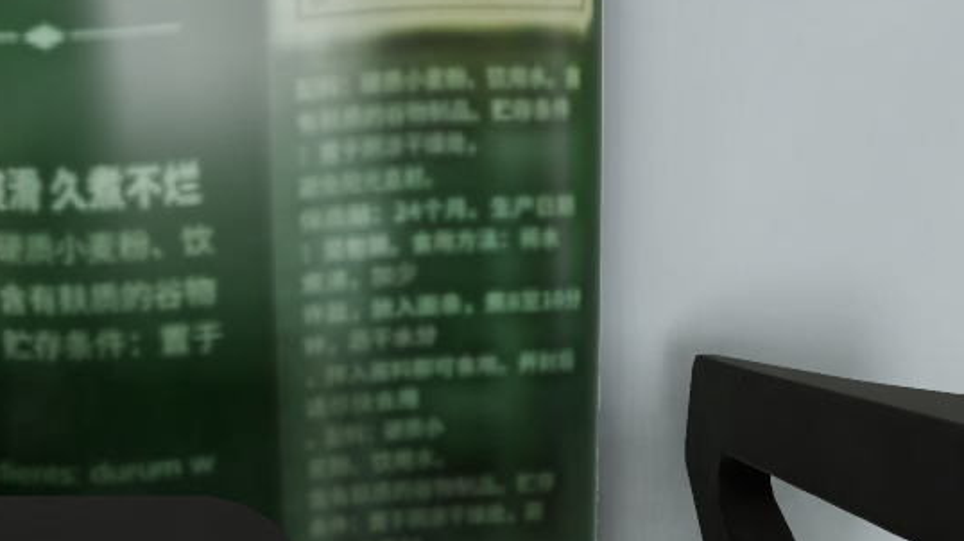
1. Tell me the along-axis distance from the gripper's tips to point (633,457). Tell me briefly.
Approx. 1.8 cm.
2. How far is point (905,291) from where the picture was taken? Tell me briefly.
Close to 16.8 cm.
3. how far do the fingers have to go forward to get to point (914,255)
Answer in a sentence.
That'd be 2.4 cm.
4. What side-to-side motion aligns the claw with point (633,457)? Tell me briefly.
Best guess: 4.3 cm right.
5. Where does point (914,255) sit laterally compared with the fingertips? Answer in a sentence.
My estimate is 8.0 cm right.
6. The gripper needs to line up with point (905,291); what side-to-side move does that take? Tell me briefly.
Maybe 7.9 cm right.
